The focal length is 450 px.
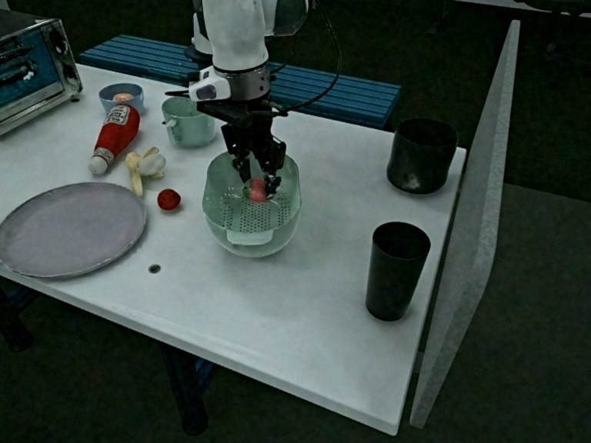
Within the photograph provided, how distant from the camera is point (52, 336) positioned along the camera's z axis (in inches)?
53.92

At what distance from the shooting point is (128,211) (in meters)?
0.92

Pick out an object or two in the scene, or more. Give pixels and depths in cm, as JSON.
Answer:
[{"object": "tall black container", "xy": [388, 289], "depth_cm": 67.2}, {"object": "pink plate", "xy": [111, 214], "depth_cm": 90.7}, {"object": "pinkish red berry", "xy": [253, 191], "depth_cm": 86.8}, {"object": "big black cup", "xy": [410, 173], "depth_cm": 94.9}, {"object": "red ketchup bottle", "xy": [116, 120], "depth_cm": 106.7}]

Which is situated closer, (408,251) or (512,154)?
(408,251)

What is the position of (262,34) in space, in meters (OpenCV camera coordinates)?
(-0.049, -0.280, 0.680)

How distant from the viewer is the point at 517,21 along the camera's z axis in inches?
34.91

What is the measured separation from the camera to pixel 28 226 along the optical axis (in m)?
0.88

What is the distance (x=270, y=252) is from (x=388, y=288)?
226 mm

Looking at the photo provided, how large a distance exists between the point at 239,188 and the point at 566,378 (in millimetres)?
1093

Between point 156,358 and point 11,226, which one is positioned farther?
point 156,358

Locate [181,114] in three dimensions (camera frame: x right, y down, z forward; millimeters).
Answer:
(-291, -273, 1164)

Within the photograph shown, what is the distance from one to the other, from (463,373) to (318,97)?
97.6 cm

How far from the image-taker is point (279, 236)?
0.76m

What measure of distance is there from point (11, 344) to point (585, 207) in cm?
217.0

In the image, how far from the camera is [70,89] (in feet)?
4.13

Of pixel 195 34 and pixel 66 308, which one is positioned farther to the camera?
pixel 66 308

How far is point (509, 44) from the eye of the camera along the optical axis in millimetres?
789

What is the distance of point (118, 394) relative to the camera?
1236 mm
